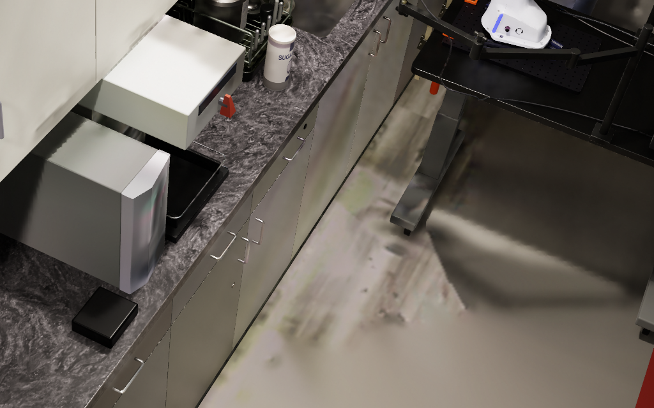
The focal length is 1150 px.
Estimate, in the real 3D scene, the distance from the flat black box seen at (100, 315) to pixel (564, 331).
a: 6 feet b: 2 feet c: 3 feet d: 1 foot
a
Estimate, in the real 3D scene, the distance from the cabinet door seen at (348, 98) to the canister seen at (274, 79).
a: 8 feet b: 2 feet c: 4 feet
b
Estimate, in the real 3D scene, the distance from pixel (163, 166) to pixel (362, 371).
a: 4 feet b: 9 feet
a
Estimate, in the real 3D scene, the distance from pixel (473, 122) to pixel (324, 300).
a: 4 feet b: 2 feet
a
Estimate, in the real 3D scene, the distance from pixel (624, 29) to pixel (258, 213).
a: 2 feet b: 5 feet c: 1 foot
b
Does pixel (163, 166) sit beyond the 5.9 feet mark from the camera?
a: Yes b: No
a
